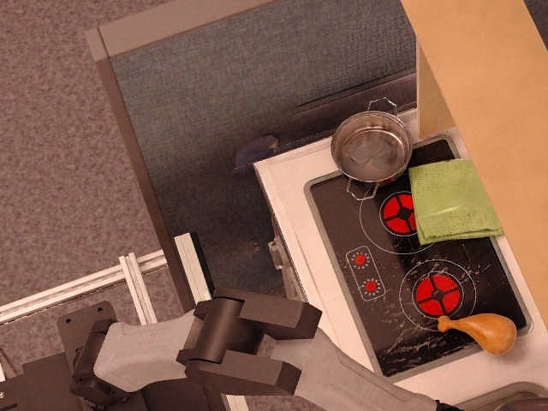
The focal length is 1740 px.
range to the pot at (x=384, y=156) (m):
2.16
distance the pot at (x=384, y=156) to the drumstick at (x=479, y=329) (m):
0.26
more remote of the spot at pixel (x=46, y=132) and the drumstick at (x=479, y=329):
spot at pixel (x=46, y=132)
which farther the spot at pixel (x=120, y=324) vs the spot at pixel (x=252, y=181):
spot at pixel (x=252, y=181)
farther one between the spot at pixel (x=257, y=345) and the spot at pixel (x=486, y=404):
spot at pixel (x=486, y=404)
